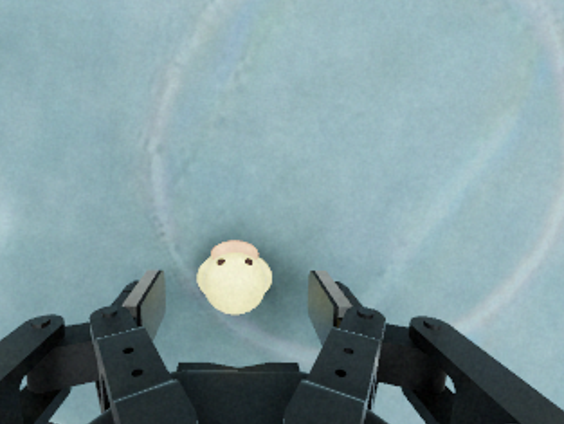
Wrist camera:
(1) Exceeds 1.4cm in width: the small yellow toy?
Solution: yes
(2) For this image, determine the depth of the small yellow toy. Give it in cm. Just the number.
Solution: 14.6
